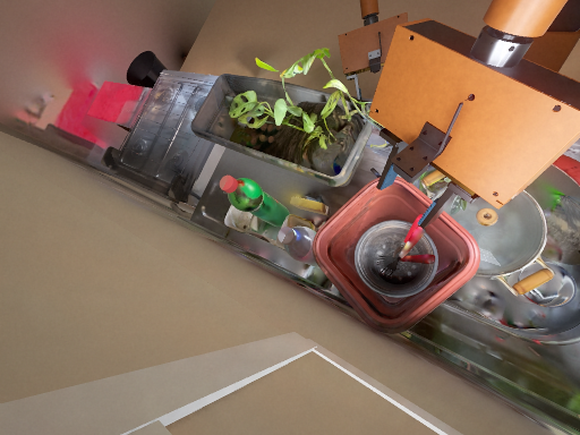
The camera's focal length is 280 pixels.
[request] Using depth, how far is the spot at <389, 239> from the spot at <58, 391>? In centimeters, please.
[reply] about 63.8 centimetres
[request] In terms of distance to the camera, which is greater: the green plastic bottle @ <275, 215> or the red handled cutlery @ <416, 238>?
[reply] the green plastic bottle
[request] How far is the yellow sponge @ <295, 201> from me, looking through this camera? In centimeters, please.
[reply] about 72.8 centimetres
